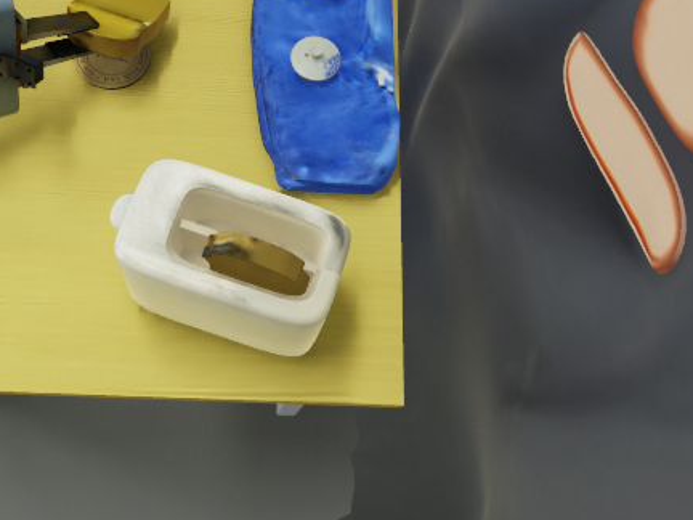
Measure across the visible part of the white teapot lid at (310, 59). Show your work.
Actual size ≈ 6.4 cm
Endpoints: (290, 59), (341, 59)
Size in the image = 341 − 290 = 51 px
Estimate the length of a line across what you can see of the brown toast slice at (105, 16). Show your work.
Actual size ≈ 10.5 cm
Endpoints: (69, 4), (157, 33)
Size in the image = √((157 − 69)² + (33 − 4)²) = 93 px
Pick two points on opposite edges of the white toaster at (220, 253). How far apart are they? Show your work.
Actual size ≈ 24.1 cm
Endpoints: (110, 216), (335, 293)
Size in the image = √((335 − 110)² + (293 − 216)²) = 238 px
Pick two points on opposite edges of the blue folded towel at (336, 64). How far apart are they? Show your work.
Actual size ≈ 18.1 cm
Endpoints: (252, 69), (394, 61)
Size in the image = √((394 − 252)² + (69 − 61)²) = 142 px
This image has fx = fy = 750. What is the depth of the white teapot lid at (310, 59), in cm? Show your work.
Distance from the camera = focal length × actual size / size in the image = 750 × 6.4 / 51 = 94.1 cm
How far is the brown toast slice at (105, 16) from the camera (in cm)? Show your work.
Distance from the camera = focal length × actual size / size in the image = 750 × 10.5 / 93 = 84.7 cm
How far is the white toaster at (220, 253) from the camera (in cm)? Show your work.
Distance from the camera = focal length × actual size / size in the image = 750 × 24.1 / 238 = 75.9 cm
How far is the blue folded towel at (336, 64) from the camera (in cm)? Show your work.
Distance from the camera = focal length × actual size / size in the image = 750 × 18.1 / 142 = 95.6 cm
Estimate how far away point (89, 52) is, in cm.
86.7
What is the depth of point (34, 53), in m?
0.84
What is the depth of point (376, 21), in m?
0.95
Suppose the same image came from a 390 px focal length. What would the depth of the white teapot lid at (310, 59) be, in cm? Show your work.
Distance from the camera = focal length × actual size / size in the image = 390 × 6.4 / 51 = 48.9 cm
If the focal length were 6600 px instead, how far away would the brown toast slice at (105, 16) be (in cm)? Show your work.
Distance from the camera = focal length × actual size / size in the image = 6600 × 10.5 / 93 = 745.2 cm
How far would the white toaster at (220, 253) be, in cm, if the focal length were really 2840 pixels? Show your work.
Distance from the camera = focal length × actual size / size in the image = 2840 × 24.1 / 238 = 287.6 cm
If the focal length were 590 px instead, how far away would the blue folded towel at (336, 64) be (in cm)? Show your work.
Distance from the camera = focal length × actual size / size in the image = 590 × 18.1 / 142 = 75.2 cm
